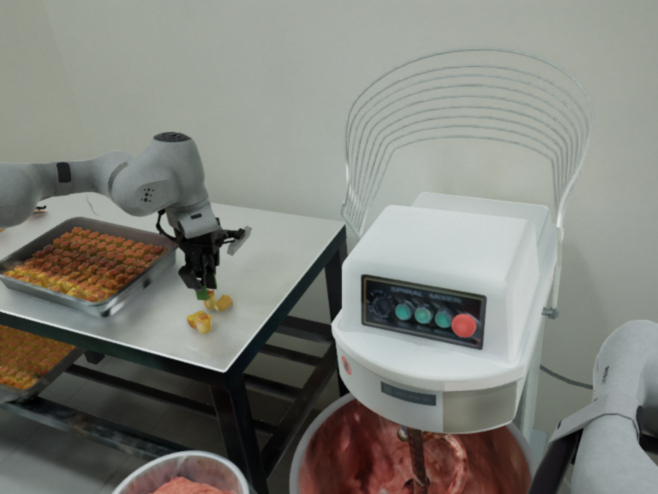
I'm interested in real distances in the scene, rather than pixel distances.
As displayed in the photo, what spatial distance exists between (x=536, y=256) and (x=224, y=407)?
67.8cm

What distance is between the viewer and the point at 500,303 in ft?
3.148

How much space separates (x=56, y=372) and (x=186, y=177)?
2.993ft

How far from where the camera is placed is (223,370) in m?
1.172

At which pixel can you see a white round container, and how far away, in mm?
(243, 484), 1211 mm

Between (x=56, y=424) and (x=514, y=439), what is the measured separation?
115.7 centimetres

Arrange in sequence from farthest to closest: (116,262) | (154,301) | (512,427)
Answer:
1. (116,262)
2. (154,301)
3. (512,427)

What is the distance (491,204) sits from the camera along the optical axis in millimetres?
1325

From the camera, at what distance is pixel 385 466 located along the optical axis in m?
1.471

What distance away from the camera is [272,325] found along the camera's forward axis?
4.325 feet

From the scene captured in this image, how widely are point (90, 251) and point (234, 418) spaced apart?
1.945ft

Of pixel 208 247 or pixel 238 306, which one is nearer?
pixel 208 247

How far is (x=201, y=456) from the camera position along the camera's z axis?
1.288m

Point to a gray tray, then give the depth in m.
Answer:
[128, 292], 1.371 m

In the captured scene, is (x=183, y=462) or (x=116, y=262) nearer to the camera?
(x=183, y=462)

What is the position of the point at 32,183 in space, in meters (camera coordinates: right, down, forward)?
(-0.485, -0.103, 1.004)

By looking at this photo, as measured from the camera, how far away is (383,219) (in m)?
1.172

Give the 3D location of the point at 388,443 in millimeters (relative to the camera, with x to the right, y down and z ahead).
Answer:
(140, 461, 1441)

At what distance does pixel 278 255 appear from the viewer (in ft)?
4.924
